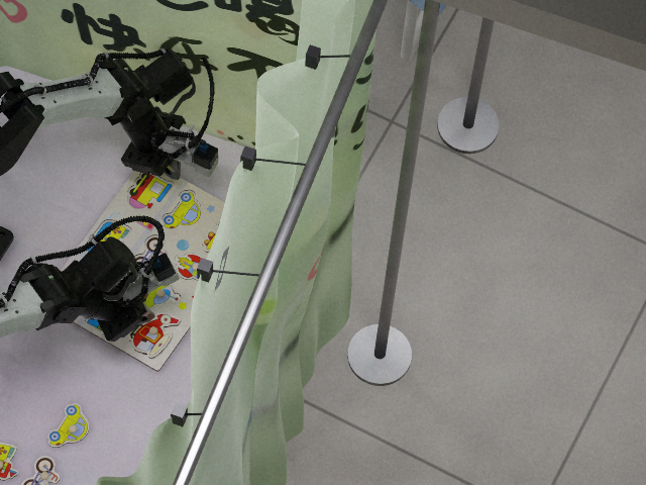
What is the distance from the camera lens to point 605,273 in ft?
15.233

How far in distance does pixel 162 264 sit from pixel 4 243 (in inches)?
13.08

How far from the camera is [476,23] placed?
4867 millimetres

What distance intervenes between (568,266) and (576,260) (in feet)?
0.068

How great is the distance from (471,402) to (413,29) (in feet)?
2.388

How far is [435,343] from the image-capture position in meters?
4.569

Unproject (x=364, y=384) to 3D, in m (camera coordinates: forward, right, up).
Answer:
(4.528, 0.078, -0.264)

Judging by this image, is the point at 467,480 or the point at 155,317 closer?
the point at 155,317

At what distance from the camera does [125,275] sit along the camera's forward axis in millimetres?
3607

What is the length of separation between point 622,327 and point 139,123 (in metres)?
1.298

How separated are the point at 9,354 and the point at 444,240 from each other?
3.886 ft

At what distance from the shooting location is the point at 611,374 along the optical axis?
179.32 inches

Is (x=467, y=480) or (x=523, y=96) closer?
(x=467, y=480)

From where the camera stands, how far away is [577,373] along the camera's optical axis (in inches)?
179.26

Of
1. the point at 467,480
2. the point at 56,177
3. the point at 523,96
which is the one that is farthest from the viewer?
the point at 523,96

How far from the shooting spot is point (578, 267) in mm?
4646

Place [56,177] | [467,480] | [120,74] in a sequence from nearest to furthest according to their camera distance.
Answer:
1. [120,74]
2. [56,177]
3. [467,480]

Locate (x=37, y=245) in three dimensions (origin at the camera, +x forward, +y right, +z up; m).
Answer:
(3.810, -0.447, -0.004)

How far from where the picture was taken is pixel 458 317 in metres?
4.592

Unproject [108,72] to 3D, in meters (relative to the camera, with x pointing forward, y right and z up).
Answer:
(3.567, -0.314, 0.249)

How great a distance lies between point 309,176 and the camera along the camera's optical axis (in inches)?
107.43

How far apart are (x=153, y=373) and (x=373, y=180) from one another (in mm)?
1095
